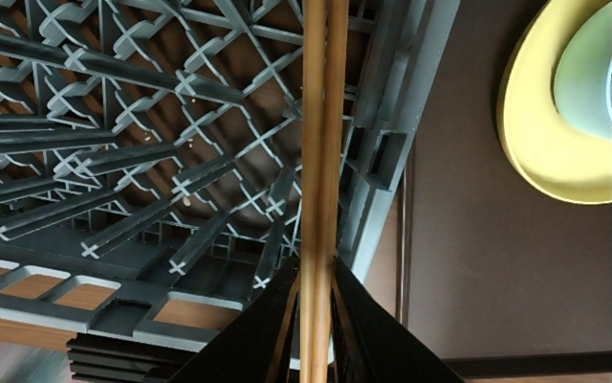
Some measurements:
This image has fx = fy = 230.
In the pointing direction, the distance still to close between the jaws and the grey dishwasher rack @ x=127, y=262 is 0.07 meters.
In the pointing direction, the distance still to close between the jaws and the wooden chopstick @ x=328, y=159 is 0.01 meters.
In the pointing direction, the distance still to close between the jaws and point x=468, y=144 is 0.13 meters.
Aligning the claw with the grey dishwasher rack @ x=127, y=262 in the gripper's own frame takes 0.16 meters to the left and 0.07 meters down.
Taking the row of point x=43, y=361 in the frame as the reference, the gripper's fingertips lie above it.
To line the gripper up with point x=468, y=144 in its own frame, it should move 0.14 meters to the right and 0.02 meters up.
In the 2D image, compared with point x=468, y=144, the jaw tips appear lower.
